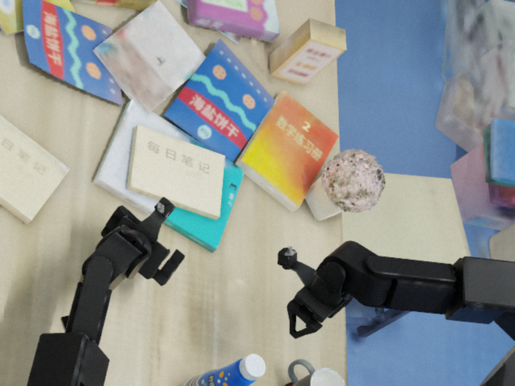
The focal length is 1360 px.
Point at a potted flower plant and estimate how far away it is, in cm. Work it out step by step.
Location: (351, 174)
Endpoints: (309, 189), (383, 174)
Apparent size = sqrt((383 - 309)**2 + (189 - 174)**2) = 76 px
Real size ~ 15.8 cm
Distance from the camera = focal length * real size / apparent size = 1360 * 15.8 / 76 = 282.7 cm
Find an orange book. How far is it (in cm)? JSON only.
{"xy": [302, 137], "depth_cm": 280.8}
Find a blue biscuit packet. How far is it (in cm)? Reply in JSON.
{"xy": [57, 30], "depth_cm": 258.7}
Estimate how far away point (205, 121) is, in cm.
268.3
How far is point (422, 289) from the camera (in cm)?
221.0
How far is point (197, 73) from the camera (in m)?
2.730
